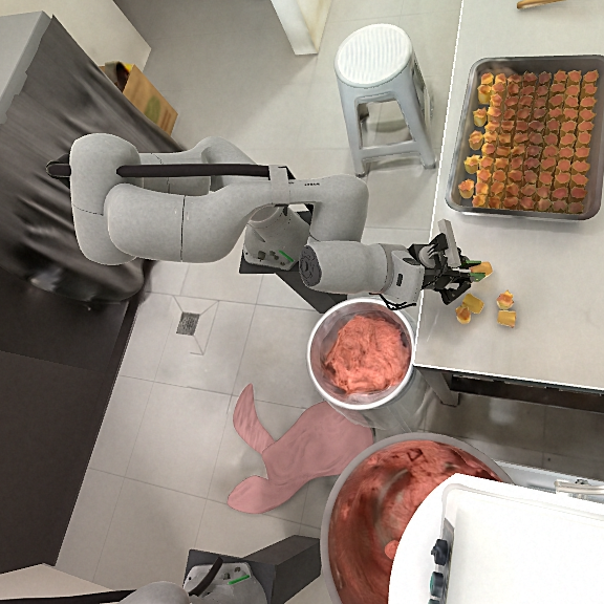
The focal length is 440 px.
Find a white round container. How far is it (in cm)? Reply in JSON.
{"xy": [363, 406], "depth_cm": 110.2}
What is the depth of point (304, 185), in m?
0.735
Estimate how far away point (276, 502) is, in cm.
164.7
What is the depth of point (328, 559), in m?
0.994
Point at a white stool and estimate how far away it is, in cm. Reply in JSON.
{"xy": [361, 64], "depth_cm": 160.3}
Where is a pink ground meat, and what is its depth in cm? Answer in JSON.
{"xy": [345, 362], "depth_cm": 119.2}
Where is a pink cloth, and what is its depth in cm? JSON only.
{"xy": [288, 469], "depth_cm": 167.0}
